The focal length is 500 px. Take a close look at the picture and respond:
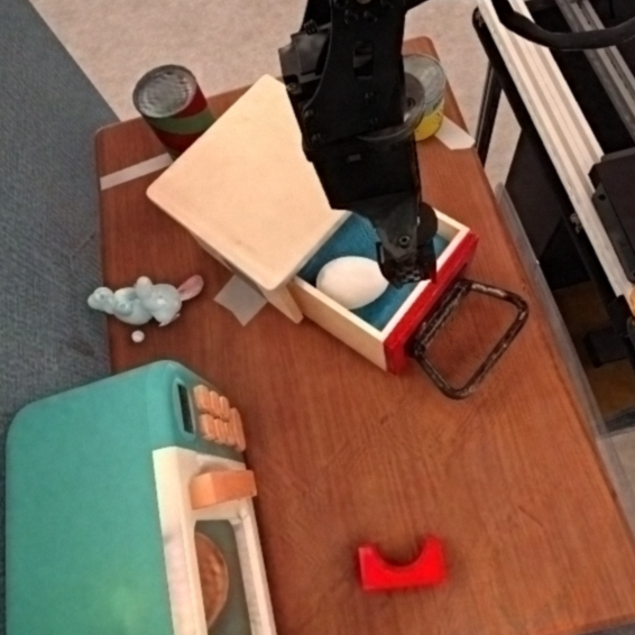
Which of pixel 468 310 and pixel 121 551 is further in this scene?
pixel 468 310

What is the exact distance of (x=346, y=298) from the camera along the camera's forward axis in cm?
38.9

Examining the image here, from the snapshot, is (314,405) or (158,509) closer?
(158,509)

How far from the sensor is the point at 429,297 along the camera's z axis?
0.367 metres

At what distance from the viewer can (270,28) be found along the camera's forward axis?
1522 millimetres

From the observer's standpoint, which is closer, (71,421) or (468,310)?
(71,421)

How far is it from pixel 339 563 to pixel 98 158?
1.609 feet

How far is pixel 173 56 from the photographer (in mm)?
1548

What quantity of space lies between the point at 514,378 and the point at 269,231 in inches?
9.29

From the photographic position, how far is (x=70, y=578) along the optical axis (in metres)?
0.277

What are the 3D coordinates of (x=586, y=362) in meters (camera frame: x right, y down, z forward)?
(0.484, 0.082, 0.884)

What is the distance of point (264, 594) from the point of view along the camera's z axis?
0.371 meters

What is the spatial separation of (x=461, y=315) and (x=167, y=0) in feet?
5.476

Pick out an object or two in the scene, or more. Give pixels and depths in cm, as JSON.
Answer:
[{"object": "blue plush toy", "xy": [143, 292], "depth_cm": 45.5}, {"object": "wooden drawer box", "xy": [237, 205], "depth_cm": 40.3}, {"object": "red arch block", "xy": [428, 573], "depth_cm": 35.6}]

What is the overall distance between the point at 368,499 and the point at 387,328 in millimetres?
147

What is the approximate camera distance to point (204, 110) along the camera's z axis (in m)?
0.499

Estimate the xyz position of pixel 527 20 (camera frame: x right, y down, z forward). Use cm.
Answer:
(7.5, -10.5, 17.7)

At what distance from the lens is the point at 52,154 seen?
0.495 metres
